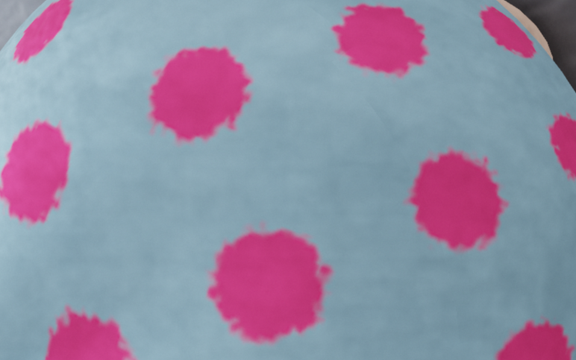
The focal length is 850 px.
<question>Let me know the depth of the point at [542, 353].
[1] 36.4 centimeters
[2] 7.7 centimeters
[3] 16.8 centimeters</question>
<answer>[2]</answer>
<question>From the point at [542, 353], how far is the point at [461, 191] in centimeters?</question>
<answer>1.7 centimeters.</answer>
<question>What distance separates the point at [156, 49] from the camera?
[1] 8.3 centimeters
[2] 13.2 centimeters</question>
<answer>[1]</answer>
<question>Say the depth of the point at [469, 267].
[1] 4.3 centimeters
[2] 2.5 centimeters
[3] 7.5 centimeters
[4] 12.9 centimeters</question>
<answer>[3]</answer>
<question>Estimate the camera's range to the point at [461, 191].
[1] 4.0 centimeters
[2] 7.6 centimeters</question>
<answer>[2]</answer>
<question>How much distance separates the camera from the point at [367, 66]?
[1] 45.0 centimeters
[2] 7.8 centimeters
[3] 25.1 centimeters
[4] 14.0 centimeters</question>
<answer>[2]</answer>
